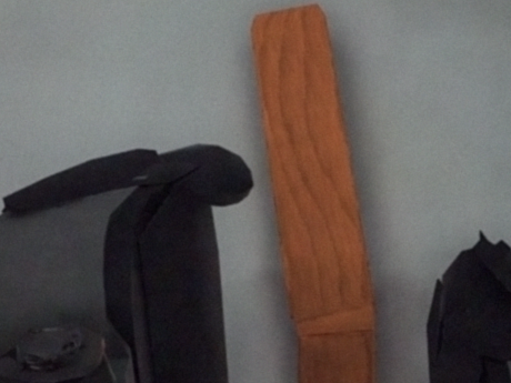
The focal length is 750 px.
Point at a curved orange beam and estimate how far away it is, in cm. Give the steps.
Pixel: (308, 207)
Endpoints: (287, 298), (373, 292)
Apparent size = sqrt((373 - 287)**2 + (298 - 292)**2) = 86 px
Physical size ~ 1.5 cm
Distance from the camera = focal length * physical size / apparent size = 750 * 1.5 / 86 = 13.1 cm
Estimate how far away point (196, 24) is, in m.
0.161
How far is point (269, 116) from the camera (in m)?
0.141
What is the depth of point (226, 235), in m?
0.147
